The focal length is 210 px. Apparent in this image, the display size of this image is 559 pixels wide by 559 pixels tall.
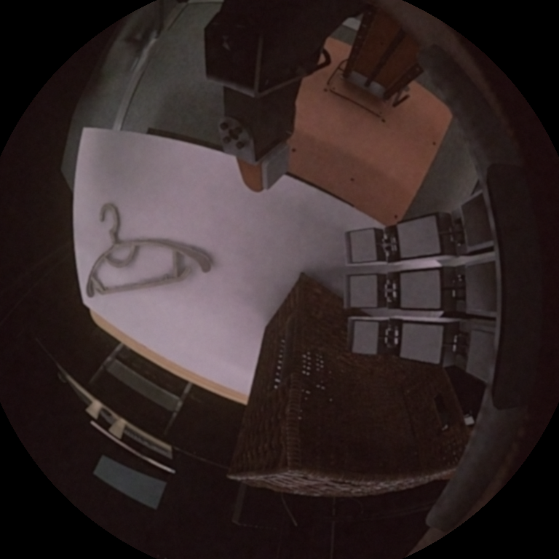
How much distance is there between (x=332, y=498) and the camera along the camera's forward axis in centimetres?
79.9

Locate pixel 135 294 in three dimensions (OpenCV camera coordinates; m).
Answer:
(-0.317, 0.033, 0.388)

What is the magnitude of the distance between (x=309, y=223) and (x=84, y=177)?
1.577 feet

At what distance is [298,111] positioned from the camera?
0.458 m

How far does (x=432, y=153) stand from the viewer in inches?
17.40

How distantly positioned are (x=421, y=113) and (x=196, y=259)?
2.410 ft

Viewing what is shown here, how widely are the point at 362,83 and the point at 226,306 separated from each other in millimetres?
643

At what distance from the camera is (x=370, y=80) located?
1.018 feet

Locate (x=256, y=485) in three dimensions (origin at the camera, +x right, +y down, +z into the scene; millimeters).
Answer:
(-23, 206, 138)

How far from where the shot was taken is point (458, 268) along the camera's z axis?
4.16 inches

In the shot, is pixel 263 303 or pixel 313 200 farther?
pixel 263 303

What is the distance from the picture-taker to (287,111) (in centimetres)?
7.7

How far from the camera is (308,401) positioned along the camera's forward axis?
27.3cm

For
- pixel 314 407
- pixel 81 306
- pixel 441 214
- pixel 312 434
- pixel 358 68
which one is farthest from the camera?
pixel 81 306

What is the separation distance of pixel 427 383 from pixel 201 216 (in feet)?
1.811

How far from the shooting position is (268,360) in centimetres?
25.0

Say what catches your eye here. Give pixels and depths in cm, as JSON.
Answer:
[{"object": "plastic clothes hanger", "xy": [207, 268], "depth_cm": 31.1}, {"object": "brown woven basket", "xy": [365, 448], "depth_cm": 23.3}]

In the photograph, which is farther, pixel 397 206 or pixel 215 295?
pixel 397 206
